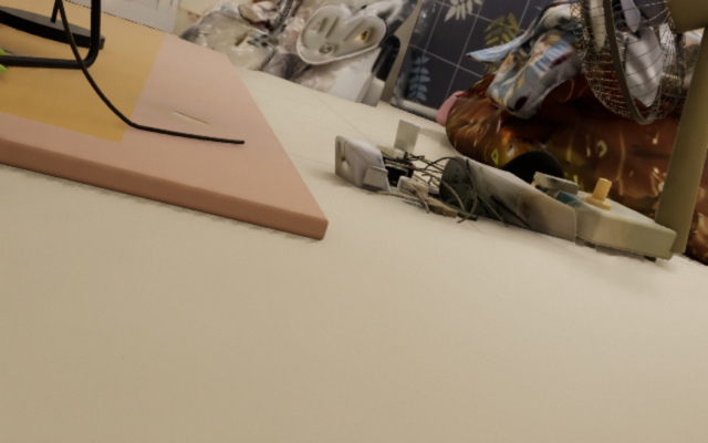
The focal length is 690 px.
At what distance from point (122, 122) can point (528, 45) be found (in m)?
1.28

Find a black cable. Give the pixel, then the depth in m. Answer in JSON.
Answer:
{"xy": [87, 75], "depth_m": 0.818}

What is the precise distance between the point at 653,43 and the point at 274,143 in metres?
0.85

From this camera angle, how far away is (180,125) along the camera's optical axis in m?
0.98

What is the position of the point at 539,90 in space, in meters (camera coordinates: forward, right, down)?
(1.751, 0.470, -0.332)

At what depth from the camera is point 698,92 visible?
51.28 inches

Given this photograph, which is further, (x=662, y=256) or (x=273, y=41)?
(x=273, y=41)

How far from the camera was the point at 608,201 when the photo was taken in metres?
1.49

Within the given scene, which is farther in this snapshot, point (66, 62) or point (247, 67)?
point (247, 67)

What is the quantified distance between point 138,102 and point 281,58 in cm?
180.0

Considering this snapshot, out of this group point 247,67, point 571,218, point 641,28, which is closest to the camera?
point 571,218

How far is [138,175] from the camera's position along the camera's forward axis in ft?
2.26

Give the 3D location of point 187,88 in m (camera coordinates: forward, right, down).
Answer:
(1.381, -0.333, -0.266)

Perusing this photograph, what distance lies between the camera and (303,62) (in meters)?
2.78

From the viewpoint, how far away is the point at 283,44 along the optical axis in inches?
111.05

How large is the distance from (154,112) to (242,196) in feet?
1.20

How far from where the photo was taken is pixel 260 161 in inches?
36.44

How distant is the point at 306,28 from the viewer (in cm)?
276.6
